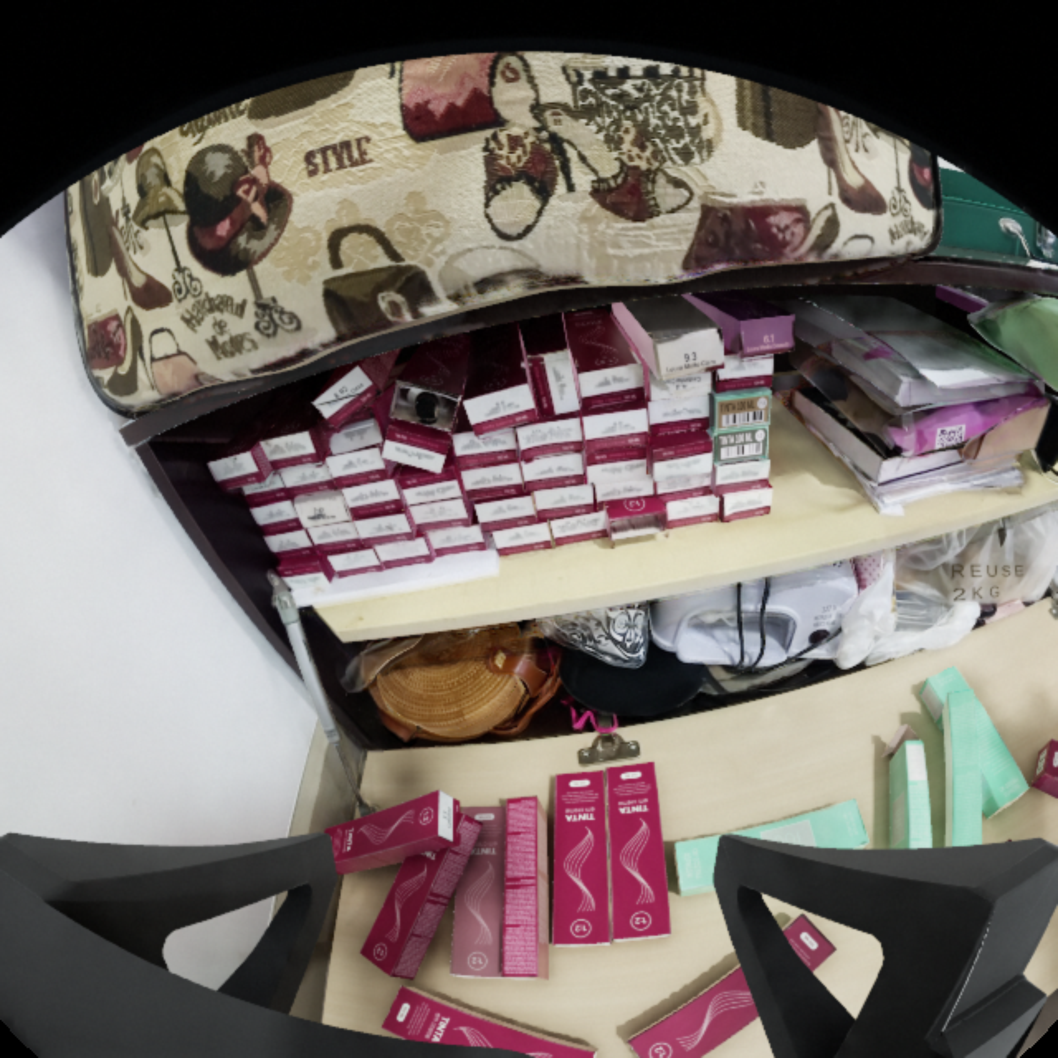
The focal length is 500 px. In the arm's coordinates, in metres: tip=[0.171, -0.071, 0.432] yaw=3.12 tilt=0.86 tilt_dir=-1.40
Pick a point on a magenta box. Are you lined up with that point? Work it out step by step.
Magenta box: at (643, 878)
Where the gripper would land if lowered straight down: (617, 954)
Offset right in the picture ≈ 0.029 m
Offset up in the picture ≈ 0.066 m
Picture right, in the arm's axes = (cos(yaw), sin(yaw)) = (cos(3.12), sin(3.12)) = (-1.000, 0.022)
Picture up, in the arm's axes = (-sin(yaw), cos(yaw)) = (-0.022, -1.000)
Move = offset right × picture right + offset up × picture up = 0.029 × (-1.000, 0.022) + 0.066 × (-0.022, -1.000) = (-0.030, -0.065) m
Target = tip + move = (0.171, -0.071) + (-0.030, -0.065) = (0.141, -0.136) m
Length of the move = √((-0.030)² + (-0.065)²) = 0.072 m
Lined up (within 0.02 m)? 0.072 ≥ 0.02, so no
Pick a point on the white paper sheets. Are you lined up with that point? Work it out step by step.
White paper sheets: at (457, 572)
Where the gripper would land if lowered straight down: (617, 954)
Offset right in the picture ≈ -0.094 m
Offset up in the picture ≈ 0.282 m
Picture right, in the arm's axes = (cos(yaw), sin(yaw)) = (cos(3.12), sin(3.12)) = (-1.000, 0.022)
Picture up, in the arm's axes = (-sin(yaw), cos(yaw)) = (-0.022, -1.000)
Move = offset right × picture right + offset up × picture up = -0.094 × (-1.000, 0.022) + 0.282 × (-0.022, -1.000) = (0.088, -0.284) m
Target = tip + move = (0.171, -0.071) + (0.088, -0.284) = (0.259, -0.355) m
Length of the move = √(0.088² + (-0.284)²) = 0.297 m
Lined up (within 0.02 m)? 0.297 ≥ 0.02, so no
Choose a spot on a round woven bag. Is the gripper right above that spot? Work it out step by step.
Round woven bag: at (470, 670)
Where the gripper would land if lowered straight down: (617, 954)
Offset right in the picture ≈ -0.127 m
Offset up in the picture ≈ 0.291 m
Picture right, in the arm's axes = (cos(yaw), sin(yaw)) = (cos(3.12), sin(3.12)) = (-1.000, 0.022)
Picture up, in the arm's axes = (-sin(yaw), cos(yaw)) = (-0.022, -1.000)
Move = offset right × picture right + offset up × picture up = -0.127 × (-1.000, 0.022) + 0.291 × (-0.022, -1.000) = (0.121, -0.294) m
Target = tip + move = (0.171, -0.071) + (0.121, -0.294) = (0.292, -0.365) m
Length of the move = √(0.121² + (-0.294)²) = 0.318 m
Lined up (within 0.02 m)? 0.318 ≥ 0.02, so no
